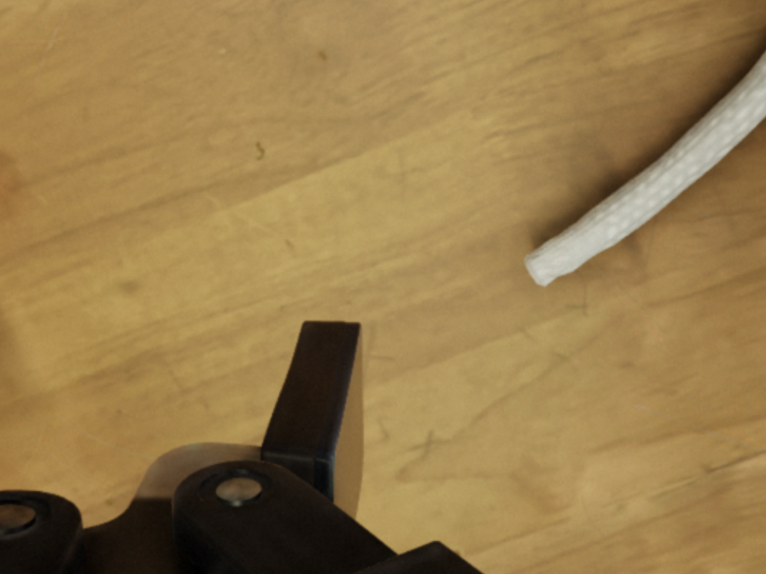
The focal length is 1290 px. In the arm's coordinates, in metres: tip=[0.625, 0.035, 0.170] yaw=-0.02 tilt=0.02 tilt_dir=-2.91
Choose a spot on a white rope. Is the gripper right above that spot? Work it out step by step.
White rope: pixel (633, 196)
Going straight down, the gripper lands at: (592, 12)
Gap right in the image ~ 0.015 m
Gap up in the image ~ -0.053 m
Image right, in the arm's axes = (cos(yaw), sin(yaw)) = (cos(-0.02), sin(-0.02)) = (1.000, -0.020)
Image up, in the arm's axes = (-sin(yaw), cos(yaw)) = (0.020, 1.000)
Move = gap right * image right + gap up * image up = 0.015 * (1.000, -0.020) + (-0.053) * (0.020, 1.000) = (0.014, -0.053) m
Target = tip + move = (0.625, 0.035) + (0.014, -0.053) = (0.639, -0.018) m
Distance to move = sqrt(0.014**2 + (-0.053)**2) = 0.055 m
Lined up (within 0.02 m)? 0.055 >= 0.02, so no
